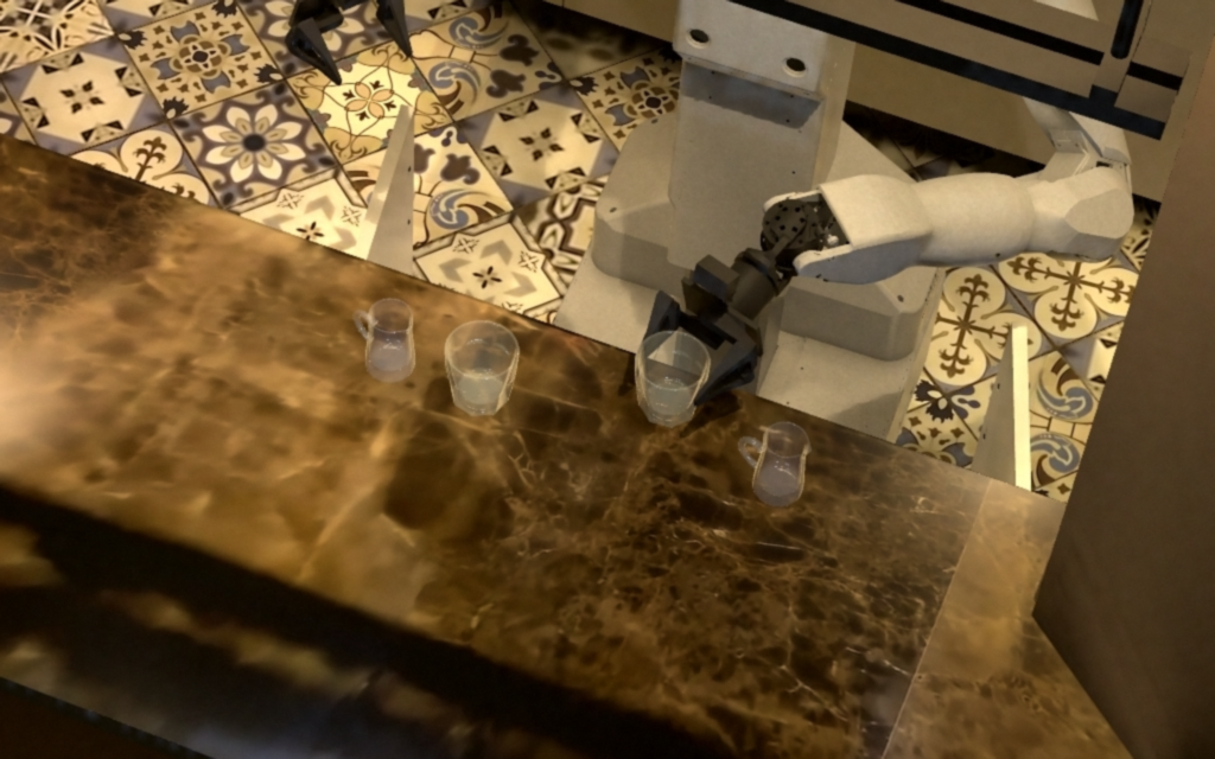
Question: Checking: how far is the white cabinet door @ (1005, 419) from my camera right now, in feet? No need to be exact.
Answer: 12 ft

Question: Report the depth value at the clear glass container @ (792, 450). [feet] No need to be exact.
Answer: 11 ft

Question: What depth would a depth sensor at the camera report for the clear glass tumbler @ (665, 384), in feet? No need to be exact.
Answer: 11 ft

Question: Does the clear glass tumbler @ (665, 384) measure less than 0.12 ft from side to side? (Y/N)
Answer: N

